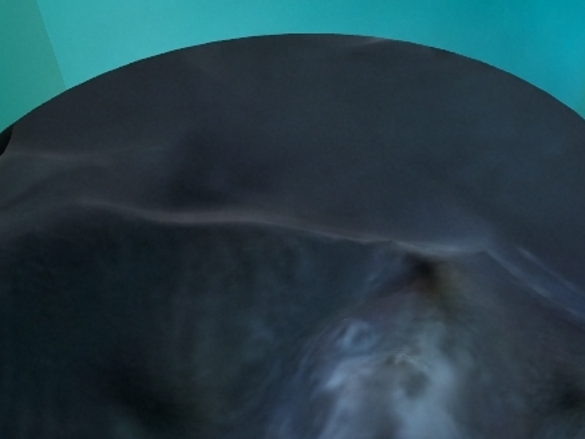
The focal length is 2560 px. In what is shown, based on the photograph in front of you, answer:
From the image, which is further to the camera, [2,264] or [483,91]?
[483,91]

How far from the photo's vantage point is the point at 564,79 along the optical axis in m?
0.404

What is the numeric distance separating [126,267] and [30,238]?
0.021 m

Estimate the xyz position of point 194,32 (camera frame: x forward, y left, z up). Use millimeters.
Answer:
(421, 16, 31)

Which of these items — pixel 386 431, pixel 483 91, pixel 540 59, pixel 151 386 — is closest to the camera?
pixel 540 59

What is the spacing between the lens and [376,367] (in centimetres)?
50.9

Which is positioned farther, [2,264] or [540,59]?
[2,264]

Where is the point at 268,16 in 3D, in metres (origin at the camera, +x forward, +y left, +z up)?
(0.421, 0.004, 0.033)

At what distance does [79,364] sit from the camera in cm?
53.9

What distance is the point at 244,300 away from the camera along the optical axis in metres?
0.543

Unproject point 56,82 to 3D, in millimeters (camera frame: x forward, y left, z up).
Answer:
(414, 38, 22)

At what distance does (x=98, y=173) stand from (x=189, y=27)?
16.4 cm

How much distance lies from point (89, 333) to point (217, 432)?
36mm

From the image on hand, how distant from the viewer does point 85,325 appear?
21.43 inches

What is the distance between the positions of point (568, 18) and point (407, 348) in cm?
12.5

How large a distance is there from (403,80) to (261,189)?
45 millimetres

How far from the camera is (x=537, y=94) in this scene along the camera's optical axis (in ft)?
1.909

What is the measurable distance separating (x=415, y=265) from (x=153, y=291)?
0.189ft

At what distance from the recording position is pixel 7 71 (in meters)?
0.408

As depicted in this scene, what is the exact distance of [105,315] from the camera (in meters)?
0.547

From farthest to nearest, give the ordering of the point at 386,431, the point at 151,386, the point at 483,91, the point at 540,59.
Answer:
the point at 483,91
the point at 151,386
the point at 386,431
the point at 540,59

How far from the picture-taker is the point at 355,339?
1.696 feet

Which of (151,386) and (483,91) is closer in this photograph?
(151,386)
